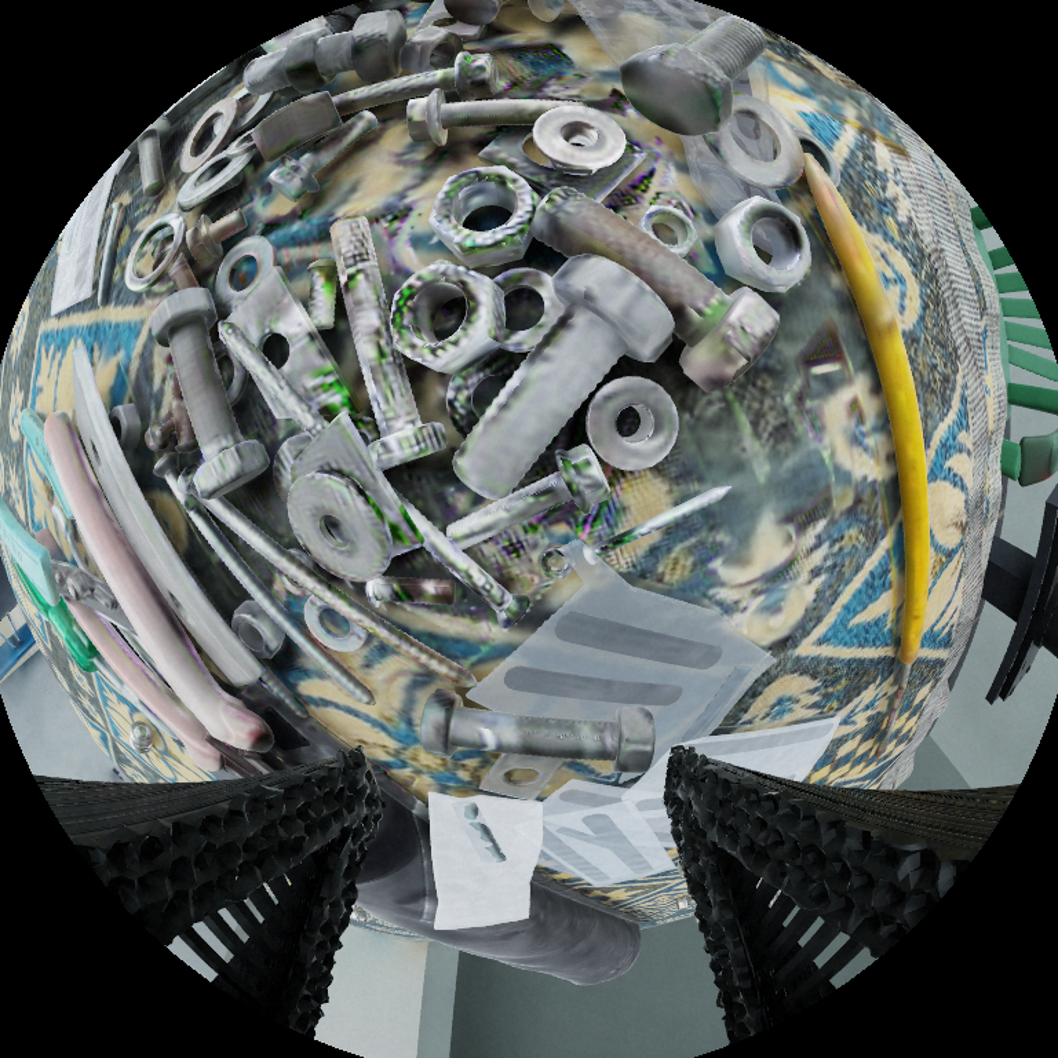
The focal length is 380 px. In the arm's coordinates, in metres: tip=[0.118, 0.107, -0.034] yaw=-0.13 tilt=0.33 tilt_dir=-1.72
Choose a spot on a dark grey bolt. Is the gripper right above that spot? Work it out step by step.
Dark grey bolt: at (500, 729)
Where the gripper would land: (524, 749)
Gap right in the image: about -0.005 m
Gap up in the image: about 0.003 m
Image right, in the arm's axes = (cos(yaw), sin(yaw)) = (cos(-0.13), sin(-0.13)) = (0.992, -0.130)
Image up, in the arm's axes = (-sin(yaw), cos(yaw)) = (0.130, 0.992)
Move = gap right * image right + gap up * image up = -0.005 * (0.992, -0.130) + 0.003 * (0.130, 0.992) = (-0.005, 0.004) m
Goal = tip + move = (0.118, 0.107) + (-0.005, 0.004) = (0.113, 0.111) m
Length of the move = sqrt((-0.005)^2 + 0.004^2) = 0.006 m
Lined up (within 0.02 m)? 0.006 < 0.02, so yes
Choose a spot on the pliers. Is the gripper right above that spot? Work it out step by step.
Pliers: at (171, 648)
Where the gripper would land: (524, 749)
Gap right in the image: about -0.103 m
Gap up in the image: about 0.015 m
Image right, in the arm's axes = (cos(yaw), sin(yaw)) = (cos(-0.13), sin(-0.13)) = (0.992, -0.130)
Image up, in the arm's axes = (-sin(yaw), cos(yaw)) = (0.130, 0.992)
Move = gap right * image right + gap up * image up = -0.103 * (0.992, -0.130) + 0.015 * (0.130, 0.992) = (-0.100, 0.028) m
Goal = tip + move = (0.118, 0.107) + (-0.100, 0.028) = (0.018, 0.135) m
Length of the move = sqrt((-0.100)^2 + 0.028^2) = 0.104 m
Lined up (within 0.02 m)? 0.104 >= 0.02, so no
